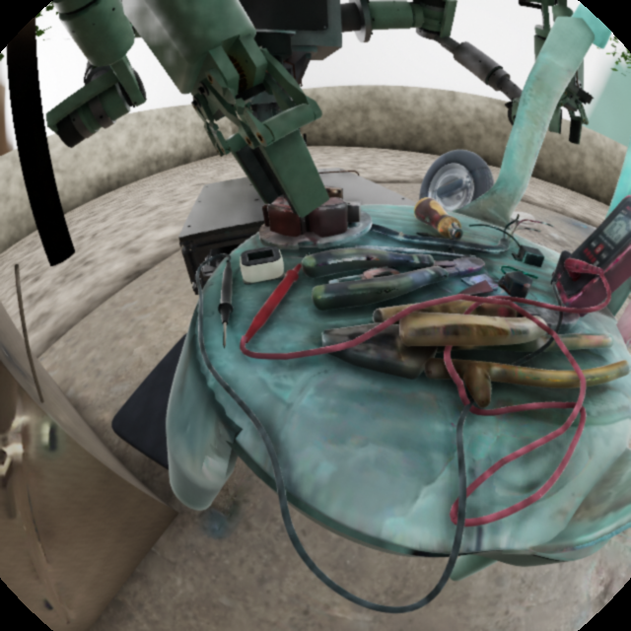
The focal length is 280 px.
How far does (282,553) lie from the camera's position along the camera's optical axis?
36.7 centimetres

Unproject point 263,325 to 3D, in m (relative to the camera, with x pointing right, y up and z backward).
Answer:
(-0.032, -0.006, -0.175)

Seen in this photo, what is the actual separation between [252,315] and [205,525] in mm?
486

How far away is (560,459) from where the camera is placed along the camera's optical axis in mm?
86

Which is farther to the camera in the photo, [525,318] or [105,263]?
[105,263]

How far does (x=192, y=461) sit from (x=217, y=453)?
23 mm

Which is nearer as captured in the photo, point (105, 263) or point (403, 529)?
point (403, 529)

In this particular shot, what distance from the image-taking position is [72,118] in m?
0.214

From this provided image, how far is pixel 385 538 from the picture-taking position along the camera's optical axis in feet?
0.268

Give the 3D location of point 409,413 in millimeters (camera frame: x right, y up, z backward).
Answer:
(44, -45, -121)

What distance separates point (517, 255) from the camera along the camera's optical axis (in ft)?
0.798

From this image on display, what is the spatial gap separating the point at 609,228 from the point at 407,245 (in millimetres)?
205

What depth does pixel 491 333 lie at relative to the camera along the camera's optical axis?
0.408 ft

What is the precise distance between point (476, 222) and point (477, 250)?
12.0cm

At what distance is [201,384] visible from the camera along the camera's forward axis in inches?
5.64

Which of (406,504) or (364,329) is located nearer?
(406,504)

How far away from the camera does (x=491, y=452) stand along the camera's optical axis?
99mm
